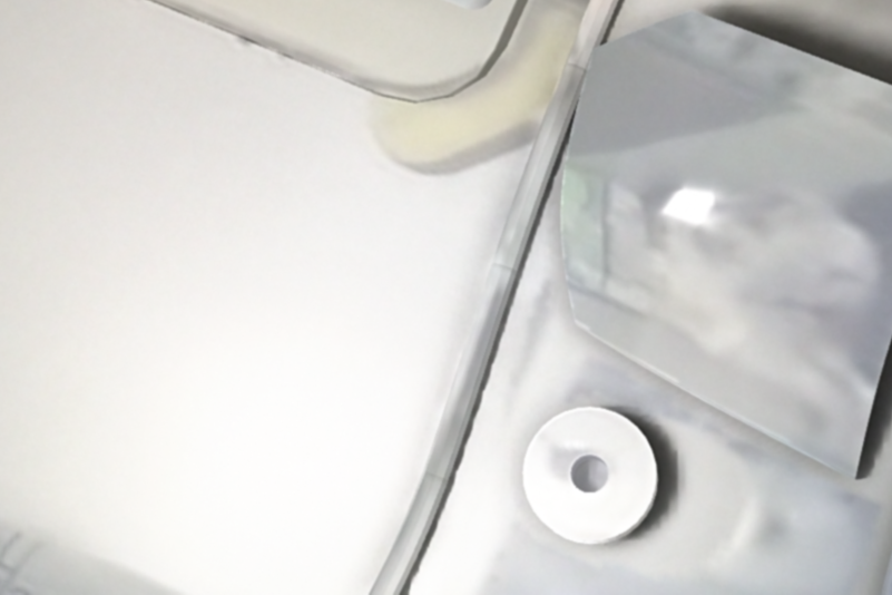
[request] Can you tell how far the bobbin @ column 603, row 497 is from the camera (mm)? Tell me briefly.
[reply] 350 mm or so.
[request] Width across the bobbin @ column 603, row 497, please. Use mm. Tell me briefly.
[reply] Somewhere near 21 mm.
